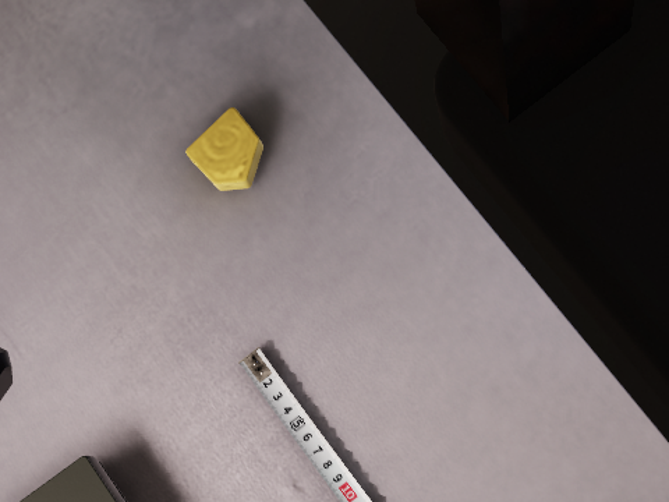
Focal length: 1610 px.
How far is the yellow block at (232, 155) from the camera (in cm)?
98.5
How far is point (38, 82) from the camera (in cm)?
103.6
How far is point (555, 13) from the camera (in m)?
1.31
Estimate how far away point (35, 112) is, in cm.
103.1
